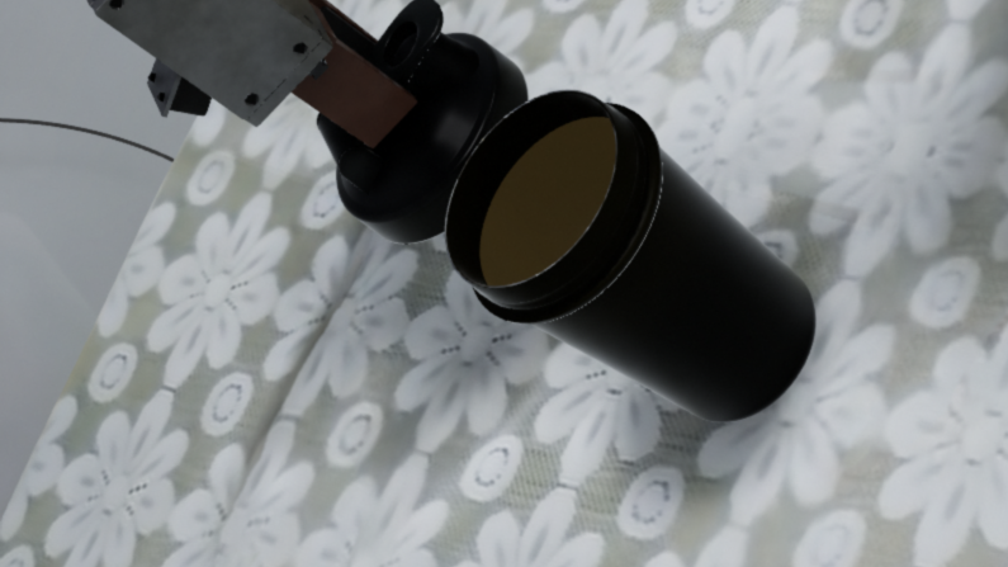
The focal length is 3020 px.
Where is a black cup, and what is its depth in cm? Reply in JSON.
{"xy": [713, 294], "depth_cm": 110.0}
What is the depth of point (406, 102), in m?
1.207
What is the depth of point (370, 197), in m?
1.230
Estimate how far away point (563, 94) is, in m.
1.098
